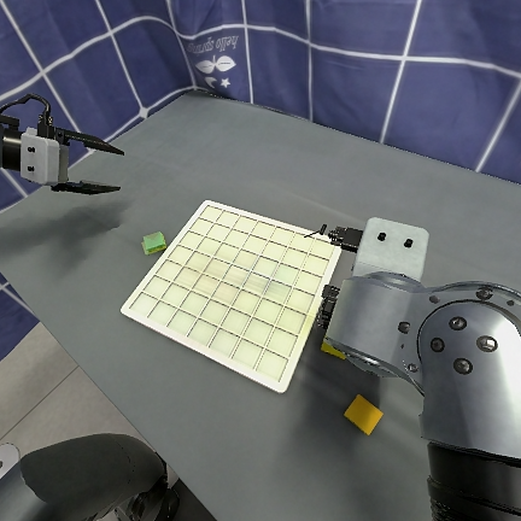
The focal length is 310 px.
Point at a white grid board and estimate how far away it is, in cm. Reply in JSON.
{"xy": [264, 285], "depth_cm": 41.0}
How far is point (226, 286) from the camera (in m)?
0.415
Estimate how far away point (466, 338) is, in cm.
12.5
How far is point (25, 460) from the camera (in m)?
0.369
